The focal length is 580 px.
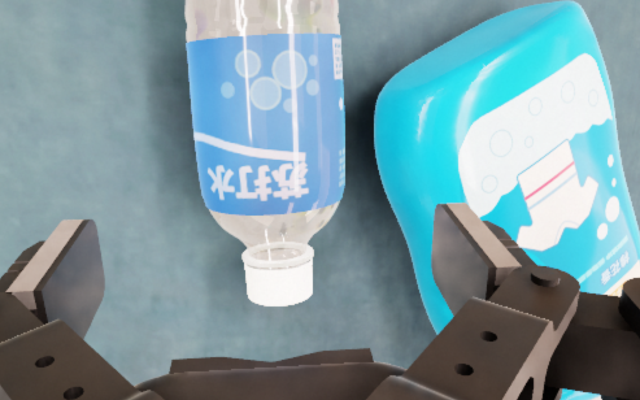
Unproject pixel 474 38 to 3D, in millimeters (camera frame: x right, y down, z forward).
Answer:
(77, -81, 293)

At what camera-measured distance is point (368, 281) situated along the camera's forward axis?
12.77 inches

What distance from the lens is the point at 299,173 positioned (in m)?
0.223

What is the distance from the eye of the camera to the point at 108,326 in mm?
263

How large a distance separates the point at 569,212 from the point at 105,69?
228mm

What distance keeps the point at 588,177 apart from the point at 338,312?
0.478ft

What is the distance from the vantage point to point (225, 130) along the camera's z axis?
22.0 centimetres

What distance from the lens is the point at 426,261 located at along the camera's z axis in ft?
0.960

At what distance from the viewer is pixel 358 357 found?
91mm

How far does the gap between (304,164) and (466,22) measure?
0.523 ft

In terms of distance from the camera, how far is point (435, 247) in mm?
152

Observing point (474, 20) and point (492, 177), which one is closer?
point (492, 177)

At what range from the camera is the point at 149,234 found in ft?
0.870

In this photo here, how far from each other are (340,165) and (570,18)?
0.135 m

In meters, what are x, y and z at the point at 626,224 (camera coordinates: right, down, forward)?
(0.165, 0.013, 0.321)

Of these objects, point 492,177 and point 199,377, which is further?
point 492,177

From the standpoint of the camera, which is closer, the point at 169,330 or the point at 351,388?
the point at 351,388

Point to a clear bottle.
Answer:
[247, 3]
